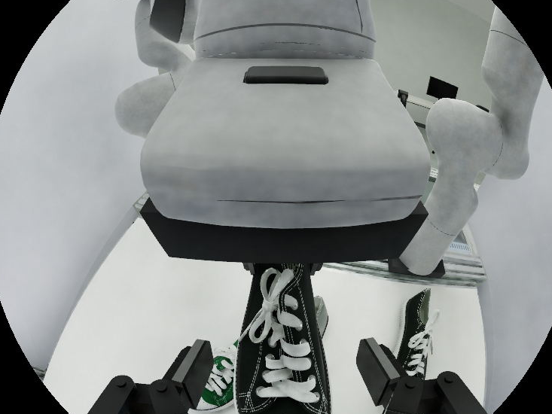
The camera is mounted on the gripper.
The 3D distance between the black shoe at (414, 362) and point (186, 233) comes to 418 mm.
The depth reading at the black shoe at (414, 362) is 226 mm.
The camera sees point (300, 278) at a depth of 169 mm.
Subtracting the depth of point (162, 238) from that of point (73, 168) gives 299 mm.
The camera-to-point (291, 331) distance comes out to 130 mm.
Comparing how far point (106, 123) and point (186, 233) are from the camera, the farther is point (106, 123).
